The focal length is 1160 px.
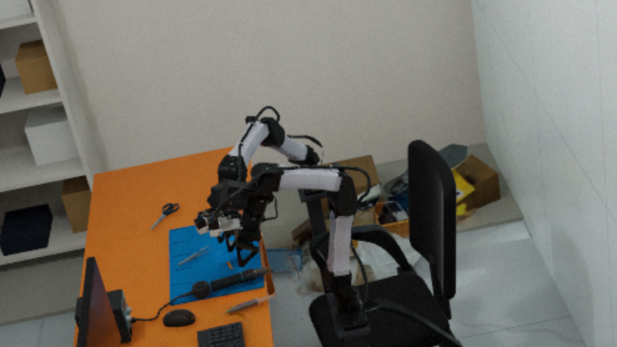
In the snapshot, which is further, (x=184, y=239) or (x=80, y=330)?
(x=184, y=239)

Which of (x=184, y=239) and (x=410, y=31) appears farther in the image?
(x=410, y=31)

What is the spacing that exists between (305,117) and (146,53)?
2.576 feet

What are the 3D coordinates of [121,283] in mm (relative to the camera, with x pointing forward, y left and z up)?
(3780, 605, -358)

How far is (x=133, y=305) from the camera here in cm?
366.4

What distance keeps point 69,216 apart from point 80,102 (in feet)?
1.71

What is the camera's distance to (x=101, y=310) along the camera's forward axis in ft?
10.35

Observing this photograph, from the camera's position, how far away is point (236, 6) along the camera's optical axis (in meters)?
5.10

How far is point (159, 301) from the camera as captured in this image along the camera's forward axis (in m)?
3.66

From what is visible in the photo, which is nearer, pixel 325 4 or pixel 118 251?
pixel 118 251

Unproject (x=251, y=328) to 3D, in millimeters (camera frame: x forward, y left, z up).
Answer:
(3448, 169, -461)

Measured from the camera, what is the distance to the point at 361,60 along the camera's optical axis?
5.29 m

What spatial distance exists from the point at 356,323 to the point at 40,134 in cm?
226.8

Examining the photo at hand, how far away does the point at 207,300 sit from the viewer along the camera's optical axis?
11.863 ft

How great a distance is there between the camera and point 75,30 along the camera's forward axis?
5085 mm

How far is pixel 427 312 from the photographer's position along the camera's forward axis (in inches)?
151.36

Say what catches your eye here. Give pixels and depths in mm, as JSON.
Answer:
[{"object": "black chair armrest", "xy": [380, 303], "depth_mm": 3578}, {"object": "hot air gun handpiece", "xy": [236, 278], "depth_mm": 3632}]

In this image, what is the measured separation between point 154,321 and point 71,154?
1775mm
